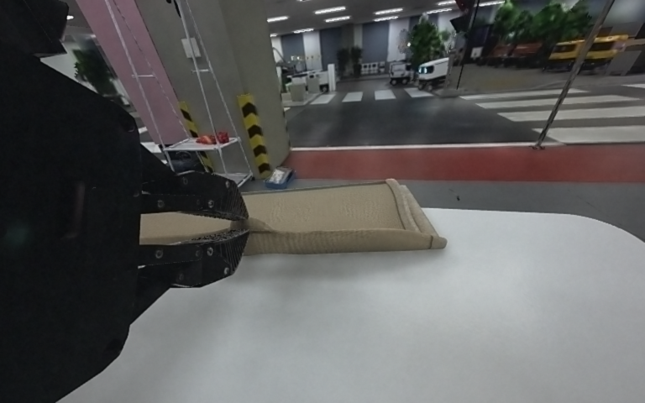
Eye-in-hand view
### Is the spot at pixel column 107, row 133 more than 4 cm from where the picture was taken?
yep

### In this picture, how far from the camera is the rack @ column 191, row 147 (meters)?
1.786

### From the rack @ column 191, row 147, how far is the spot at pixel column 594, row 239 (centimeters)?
217.4

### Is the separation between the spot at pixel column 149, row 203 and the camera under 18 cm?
yep

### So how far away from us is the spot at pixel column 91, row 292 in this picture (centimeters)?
5.6

